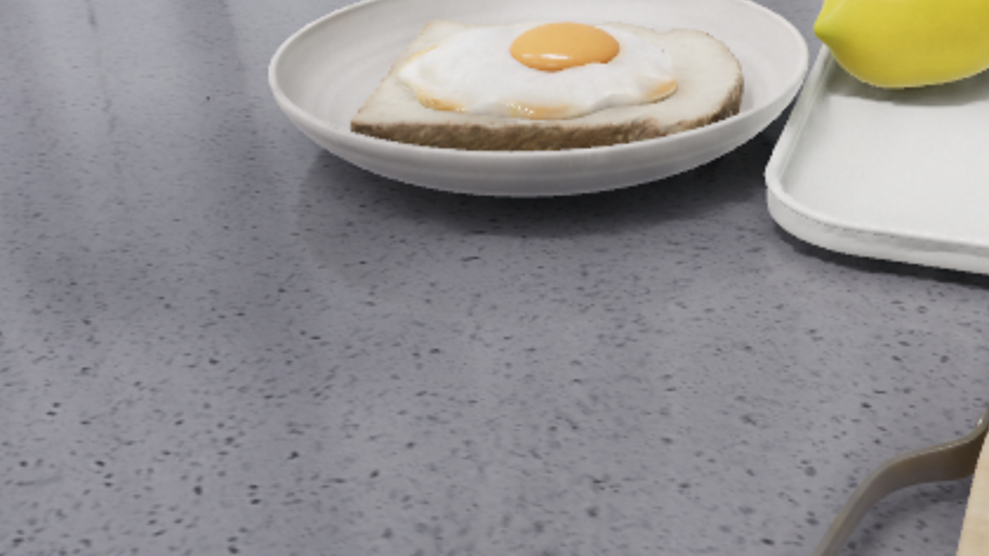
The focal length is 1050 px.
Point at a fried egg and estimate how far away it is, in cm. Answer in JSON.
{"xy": [472, 71], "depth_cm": 36.8}
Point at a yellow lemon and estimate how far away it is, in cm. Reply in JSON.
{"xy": [895, 36], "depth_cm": 37.7}
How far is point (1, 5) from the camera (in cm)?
54.6
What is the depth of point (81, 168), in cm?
37.3
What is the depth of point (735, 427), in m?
0.244
